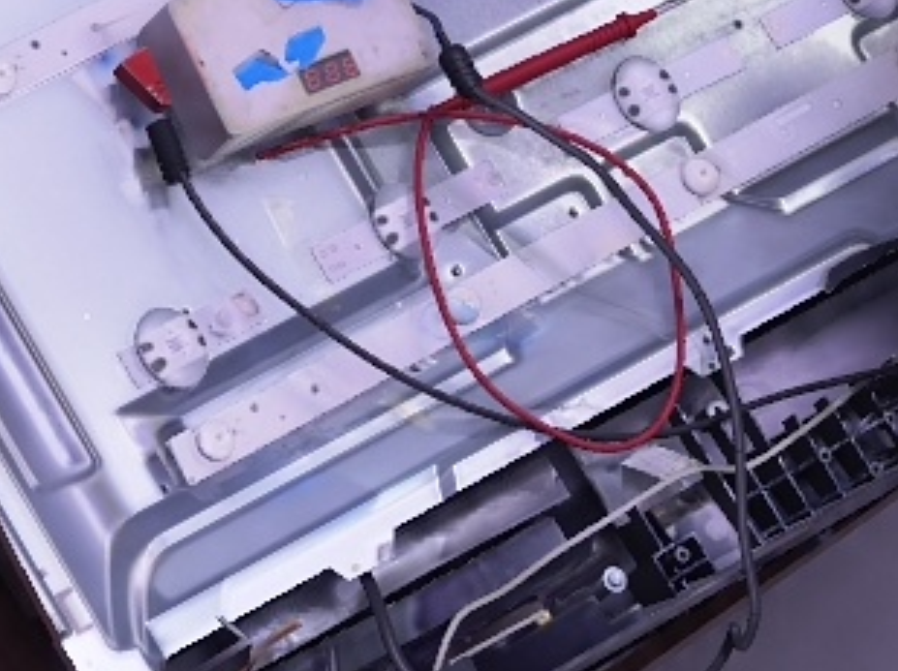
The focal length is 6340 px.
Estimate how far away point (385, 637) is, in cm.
216.4
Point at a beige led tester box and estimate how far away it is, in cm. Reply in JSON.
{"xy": [216, 18], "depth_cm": 221.8}
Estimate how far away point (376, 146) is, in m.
2.269
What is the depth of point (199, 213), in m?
2.201
